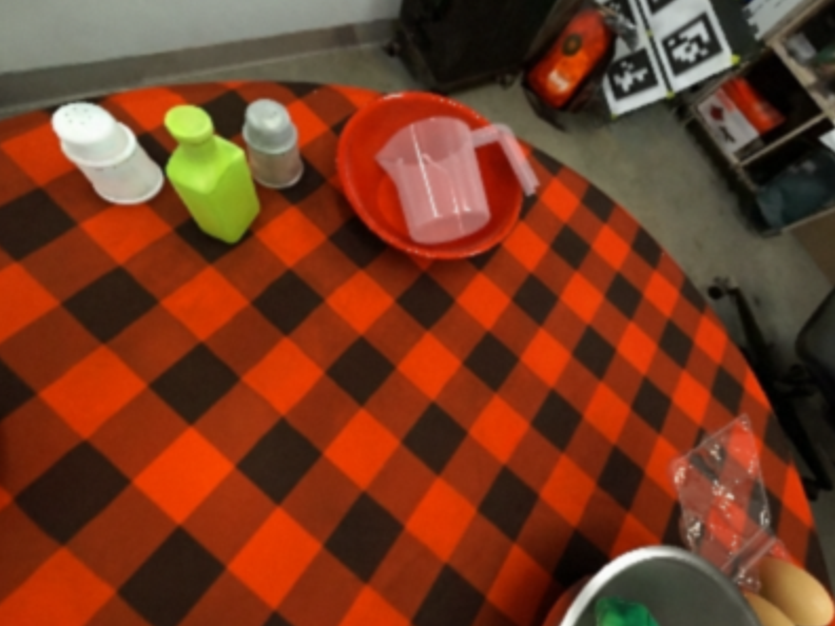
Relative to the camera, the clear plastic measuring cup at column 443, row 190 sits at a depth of 0.301m.
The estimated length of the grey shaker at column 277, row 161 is 0.074m.
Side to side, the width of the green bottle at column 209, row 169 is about 0.048m.
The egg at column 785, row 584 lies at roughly 0.317m from the camera.
